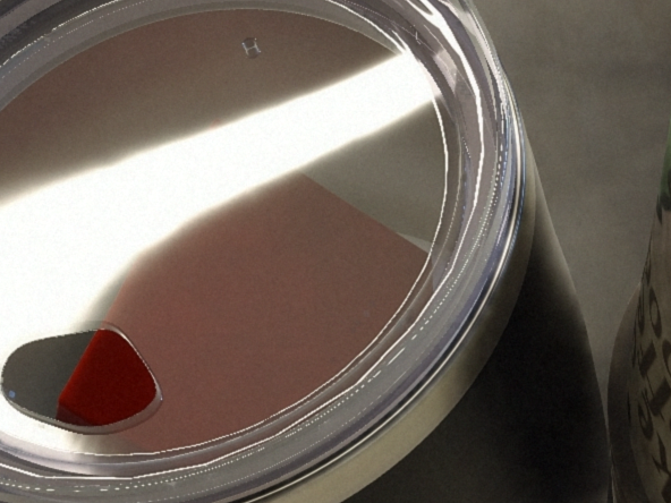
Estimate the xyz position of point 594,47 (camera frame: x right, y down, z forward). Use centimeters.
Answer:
(5.5, -4.4, 29.9)

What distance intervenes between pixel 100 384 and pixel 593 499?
7.2 centimetres

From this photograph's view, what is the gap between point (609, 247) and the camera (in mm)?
273

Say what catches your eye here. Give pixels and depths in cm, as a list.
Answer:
- clear tumbler lid (295, 40): 16.7 cm

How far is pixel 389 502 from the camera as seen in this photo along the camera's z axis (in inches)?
5.68

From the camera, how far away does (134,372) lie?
0.165 metres

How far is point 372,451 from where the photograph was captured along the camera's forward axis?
0.136 metres

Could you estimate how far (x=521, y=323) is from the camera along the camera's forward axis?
0.150 metres

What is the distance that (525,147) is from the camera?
0.150m

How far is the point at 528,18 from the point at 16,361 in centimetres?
14.8

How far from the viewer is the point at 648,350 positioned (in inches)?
7.51

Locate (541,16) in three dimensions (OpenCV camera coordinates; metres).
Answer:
(0.045, -0.051, 0.307)

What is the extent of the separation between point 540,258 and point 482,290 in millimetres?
15

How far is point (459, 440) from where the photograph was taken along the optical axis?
0.147 meters
